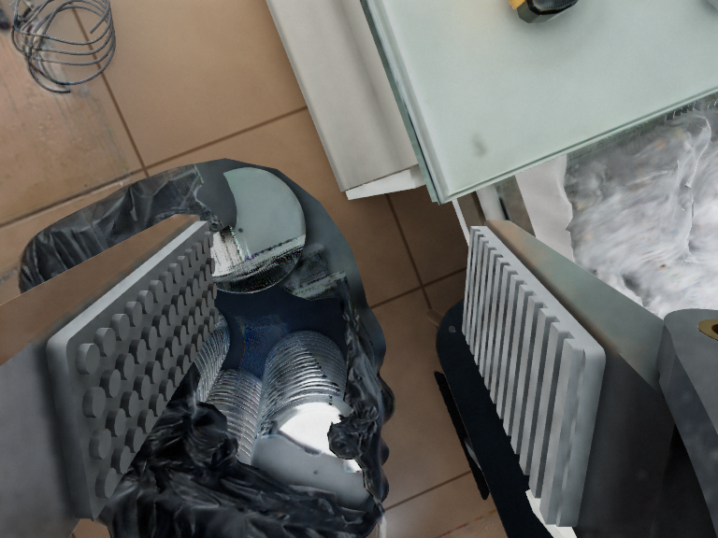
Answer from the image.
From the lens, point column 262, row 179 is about 62.8 cm away.
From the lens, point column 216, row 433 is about 58.6 cm away.
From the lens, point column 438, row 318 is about 88.1 cm away.
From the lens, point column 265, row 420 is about 67.3 cm away.
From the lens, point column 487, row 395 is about 85.3 cm away.
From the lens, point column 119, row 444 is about 6.6 cm away.
